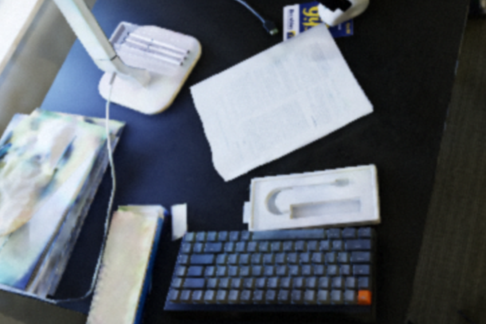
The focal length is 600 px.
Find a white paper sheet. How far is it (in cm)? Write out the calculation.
Position in the image: (279, 105)
Opposite edges: (207, 136), (347, 67)
Size in the image = √((347 − 207)² + (136 − 67)²) = 156 px
Actual size ≈ 27.8 cm
Distance = focal length × actual size ÷ size in the image = 600 × 27.8 ÷ 156 = 106.9 cm
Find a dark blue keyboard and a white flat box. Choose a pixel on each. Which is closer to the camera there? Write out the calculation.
Dark blue keyboard: at (330, 293), depth ≈ 84.3 cm
White flat box: at (300, 205), depth ≈ 95.6 cm
Depths: 84.3 < 95.6
Closer to the camera: dark blue keyboard
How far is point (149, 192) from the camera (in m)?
1.047
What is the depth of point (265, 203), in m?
0.966
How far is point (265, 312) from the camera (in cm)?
85.8
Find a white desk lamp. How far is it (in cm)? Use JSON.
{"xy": [138, 96], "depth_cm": 114.5}
